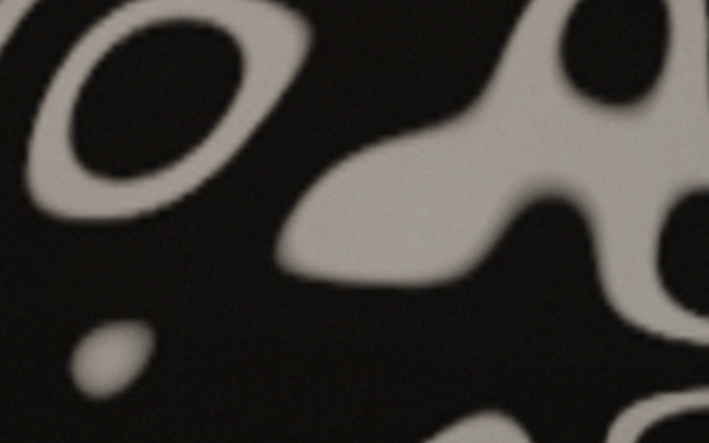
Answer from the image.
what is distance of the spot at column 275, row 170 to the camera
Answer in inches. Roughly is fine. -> 3
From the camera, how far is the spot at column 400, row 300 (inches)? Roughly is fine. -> 4
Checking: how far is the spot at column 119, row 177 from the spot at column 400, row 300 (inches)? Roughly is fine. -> 1
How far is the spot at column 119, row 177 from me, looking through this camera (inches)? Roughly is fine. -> 3
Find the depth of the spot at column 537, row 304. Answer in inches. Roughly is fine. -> 4
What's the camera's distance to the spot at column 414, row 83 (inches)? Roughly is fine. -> 3
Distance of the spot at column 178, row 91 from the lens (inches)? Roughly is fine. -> 3
